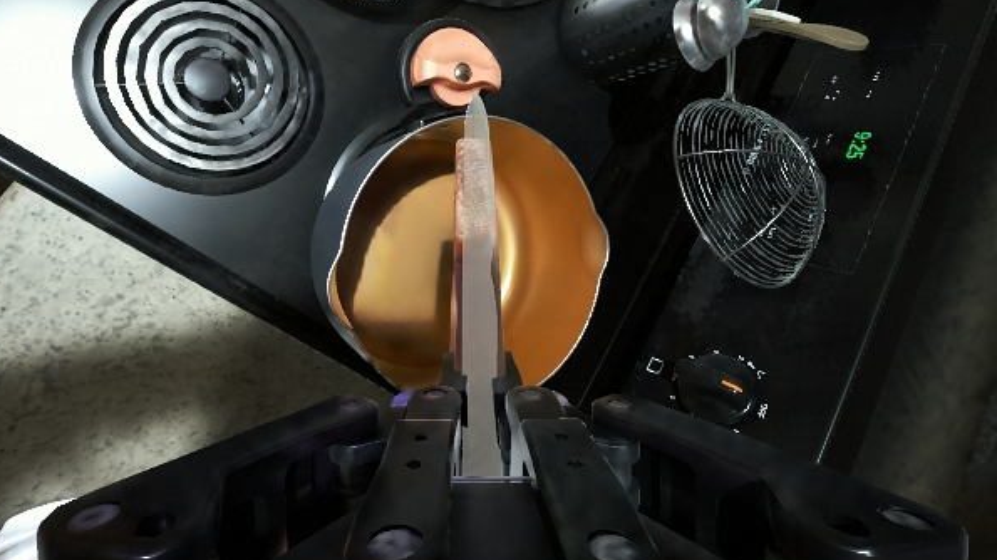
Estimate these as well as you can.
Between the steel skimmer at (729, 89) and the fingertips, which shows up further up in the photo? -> In the photo, the steel skimmer at (729, 89) appears further up.
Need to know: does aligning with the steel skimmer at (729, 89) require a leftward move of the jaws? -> no
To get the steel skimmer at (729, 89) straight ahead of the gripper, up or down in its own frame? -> The gripper should go up.
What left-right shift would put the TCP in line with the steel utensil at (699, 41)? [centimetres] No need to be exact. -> Roughly 18 cm to the right.
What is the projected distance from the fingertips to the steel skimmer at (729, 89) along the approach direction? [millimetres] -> About 265 mm along the axis.
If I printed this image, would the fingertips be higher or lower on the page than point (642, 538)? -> The fingertips are higher in the image.
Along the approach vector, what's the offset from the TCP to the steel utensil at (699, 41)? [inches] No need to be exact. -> About 10 in.
